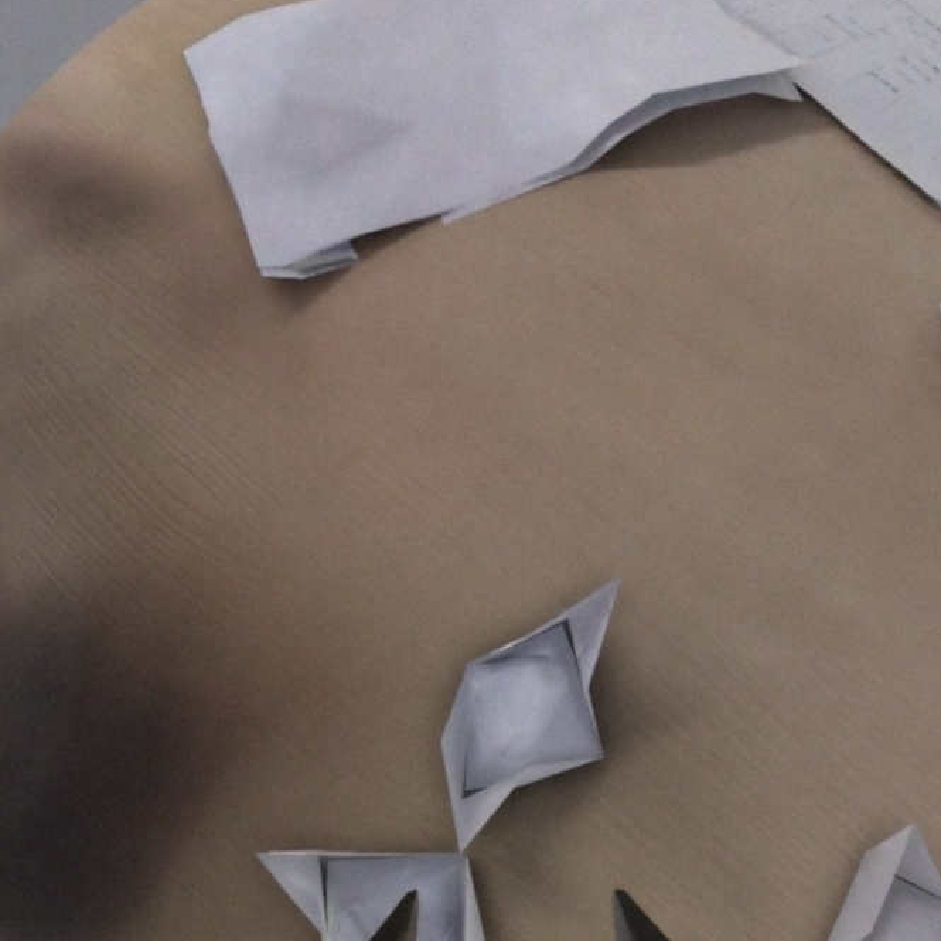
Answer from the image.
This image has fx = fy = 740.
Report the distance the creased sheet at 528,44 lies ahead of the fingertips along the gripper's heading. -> About 9.0 in along the axis.
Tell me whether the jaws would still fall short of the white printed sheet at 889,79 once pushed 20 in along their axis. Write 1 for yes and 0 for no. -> 0
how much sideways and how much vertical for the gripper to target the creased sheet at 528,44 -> 0.5 in to the right and 12.1 in up, then it's aligned.
